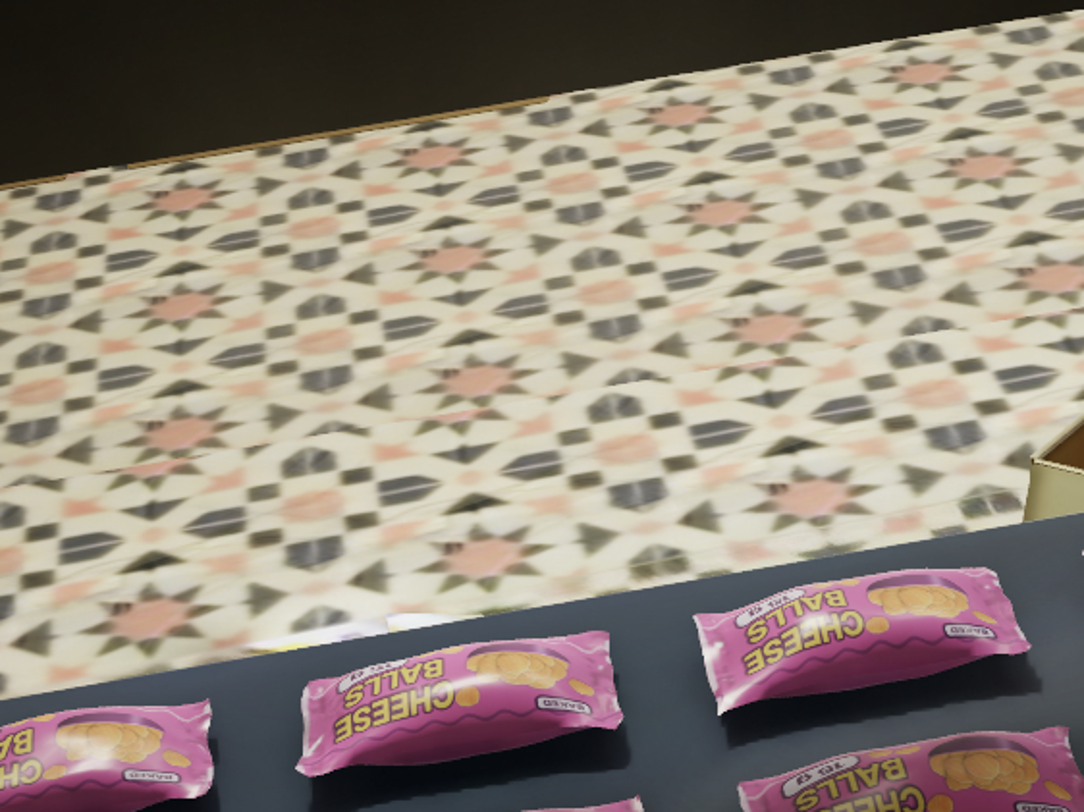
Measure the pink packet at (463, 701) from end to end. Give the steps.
Actual size: about 13.0 cm
Edges: (304, 728), (613, 676)
Size in the image = sqrt((613 - 304)^2 + (728 - 676)^2) = 313 px
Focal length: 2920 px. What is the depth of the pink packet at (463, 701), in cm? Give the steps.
Depth = focal length * actual size / size in the image = 2920 * 13.0 / 313 = 121.3 cm
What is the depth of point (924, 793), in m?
1.096
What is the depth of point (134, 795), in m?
1.182
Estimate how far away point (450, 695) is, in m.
1.195
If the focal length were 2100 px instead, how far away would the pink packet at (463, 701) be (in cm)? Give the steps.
Depth = focal length * actual size / size in the image = 2100 * 13.0 / 313 = 87.2 cm
